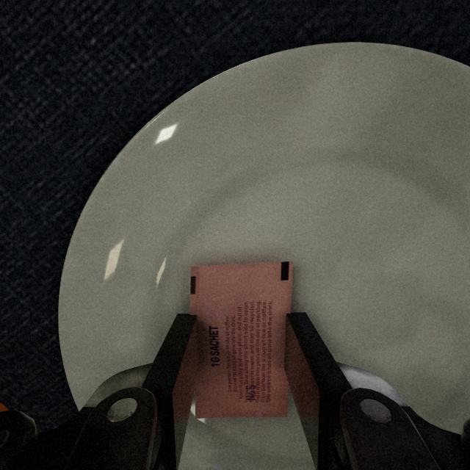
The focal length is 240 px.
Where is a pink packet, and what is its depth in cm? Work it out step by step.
Location: (238, 324)
Edge pixels: (198, 340), (284, 340)
Size in the image = 284 - 198 = 86 px
Physical size ≈ 3.2 cm
Distance = focal length * physical size / size in the image = 240 * 3.2 / 86 = 8.9 cm
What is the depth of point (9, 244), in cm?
9.0
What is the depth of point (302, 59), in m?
0.069
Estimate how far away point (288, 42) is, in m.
0.080
